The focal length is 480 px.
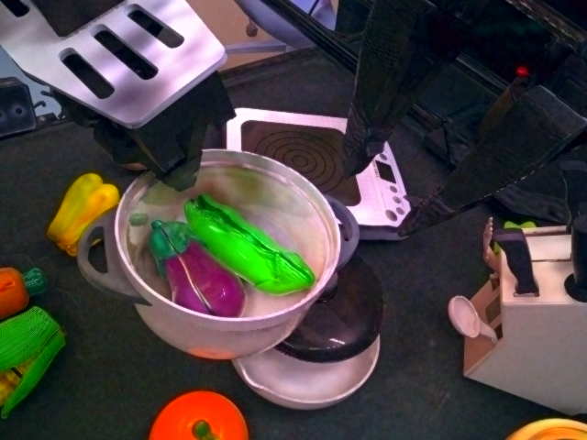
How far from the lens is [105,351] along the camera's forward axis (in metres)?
0.344

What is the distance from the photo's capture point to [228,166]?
0.957ft

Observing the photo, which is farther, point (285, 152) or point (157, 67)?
point (285, 152)

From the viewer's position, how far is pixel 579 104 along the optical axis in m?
0.146

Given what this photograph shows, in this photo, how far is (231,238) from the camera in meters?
0.284

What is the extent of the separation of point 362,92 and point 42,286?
0.902ft

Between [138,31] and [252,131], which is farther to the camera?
[252,131]

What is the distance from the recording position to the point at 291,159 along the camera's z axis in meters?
0.470

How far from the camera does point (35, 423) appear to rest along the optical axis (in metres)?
0.306

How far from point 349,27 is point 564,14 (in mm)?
825

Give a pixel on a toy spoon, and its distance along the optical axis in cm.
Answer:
(469, 322), 34.3 cm

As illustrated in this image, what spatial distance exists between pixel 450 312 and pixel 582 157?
276 millimetres

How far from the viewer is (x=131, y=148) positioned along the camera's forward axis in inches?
8.43

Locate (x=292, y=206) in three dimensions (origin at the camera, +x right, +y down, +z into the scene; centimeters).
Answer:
(-0.1, -0.8, 29.8)

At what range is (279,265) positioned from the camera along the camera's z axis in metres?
0.274

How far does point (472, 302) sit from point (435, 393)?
0.289 ft

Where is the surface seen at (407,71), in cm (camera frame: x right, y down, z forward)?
(4.9, -6.3, 20.4)

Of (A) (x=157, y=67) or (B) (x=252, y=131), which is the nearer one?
(A) (x=157, y=67)

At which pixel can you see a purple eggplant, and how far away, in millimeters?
(224,280), 246 millimeters
